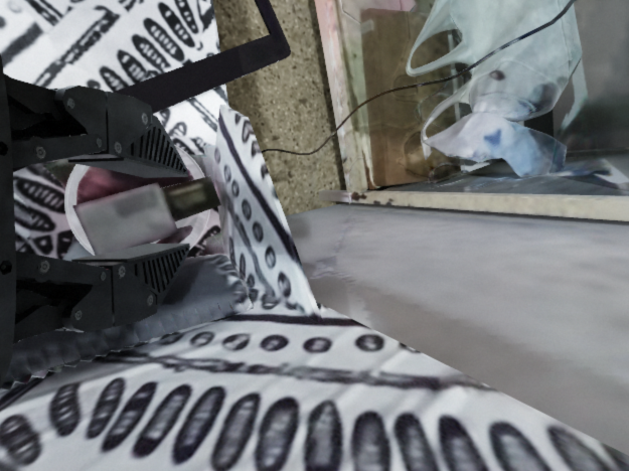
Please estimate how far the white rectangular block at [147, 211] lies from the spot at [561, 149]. around 893 mm
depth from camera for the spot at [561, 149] around 784 mm
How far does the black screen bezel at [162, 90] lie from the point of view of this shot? around 220 mm
